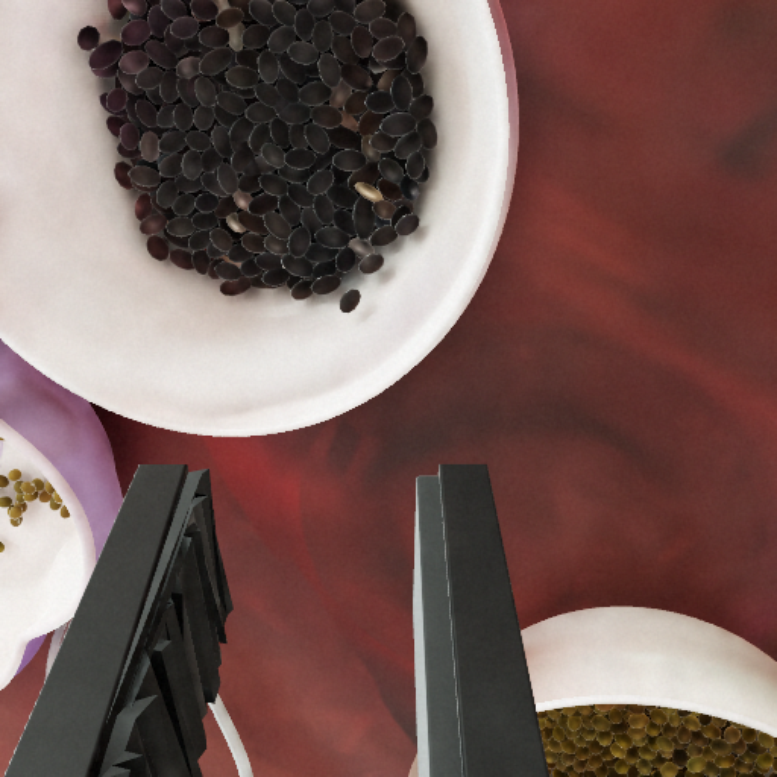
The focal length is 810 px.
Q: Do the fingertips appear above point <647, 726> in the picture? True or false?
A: true
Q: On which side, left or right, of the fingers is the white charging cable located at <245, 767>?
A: left
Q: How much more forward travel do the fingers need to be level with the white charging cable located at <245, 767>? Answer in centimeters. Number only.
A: 6
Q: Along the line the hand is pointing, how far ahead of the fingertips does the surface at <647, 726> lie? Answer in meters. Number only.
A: 0.05
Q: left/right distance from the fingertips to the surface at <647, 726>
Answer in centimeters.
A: right by 9
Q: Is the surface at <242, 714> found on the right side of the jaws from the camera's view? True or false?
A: false
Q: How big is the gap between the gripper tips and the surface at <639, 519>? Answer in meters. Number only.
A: 0.14
